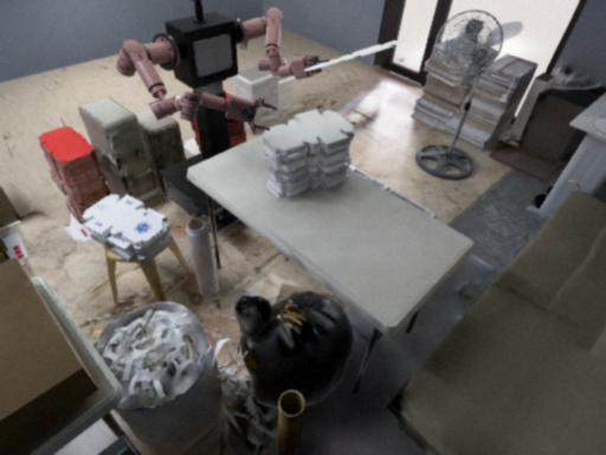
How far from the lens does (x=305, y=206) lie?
1.768 m

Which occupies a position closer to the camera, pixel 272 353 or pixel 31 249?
pixel 272 353

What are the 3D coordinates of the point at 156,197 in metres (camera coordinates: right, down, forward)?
(-1.021, -0.211, 2.739)

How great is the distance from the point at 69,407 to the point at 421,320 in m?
1.759

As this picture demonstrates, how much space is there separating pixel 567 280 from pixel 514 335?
1.684 feet

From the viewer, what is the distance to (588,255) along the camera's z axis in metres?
2.085

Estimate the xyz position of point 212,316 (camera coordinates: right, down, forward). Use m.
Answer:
(-0.505, 0.498, 2.185)

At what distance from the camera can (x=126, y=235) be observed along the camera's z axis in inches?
71.11

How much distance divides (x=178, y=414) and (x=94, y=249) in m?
1.487

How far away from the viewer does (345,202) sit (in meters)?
1.806

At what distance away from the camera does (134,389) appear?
1.282m

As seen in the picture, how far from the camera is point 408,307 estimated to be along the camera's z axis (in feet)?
4.619

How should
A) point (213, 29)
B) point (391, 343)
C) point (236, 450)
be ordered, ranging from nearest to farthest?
1. point (236, 450)
2. point (213, 29)
3. point (391, 343)

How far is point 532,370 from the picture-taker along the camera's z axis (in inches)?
62.65

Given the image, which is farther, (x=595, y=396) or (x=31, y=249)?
(x=31, y=249)

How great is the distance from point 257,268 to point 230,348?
0.560m

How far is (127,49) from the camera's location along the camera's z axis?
65.55 inches
